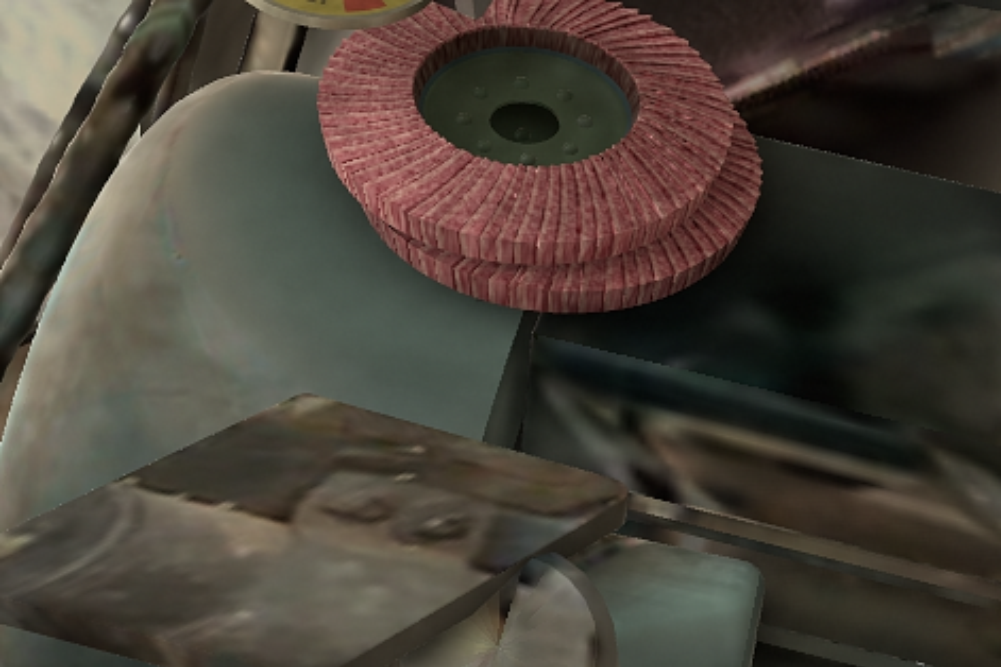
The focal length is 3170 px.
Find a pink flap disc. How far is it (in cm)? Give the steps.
Location: (477, 181)
Edges: (323, 132), (730, 132)
Size in the image = 730 - 323 = 407 px
Actual size: about 10.0 cm
Depth = focal length * actual size / size in the image = 3170 * 10.0 / 407 = 77.9 cm
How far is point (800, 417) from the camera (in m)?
0.751
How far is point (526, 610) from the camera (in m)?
0.669
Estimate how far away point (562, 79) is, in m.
0.801
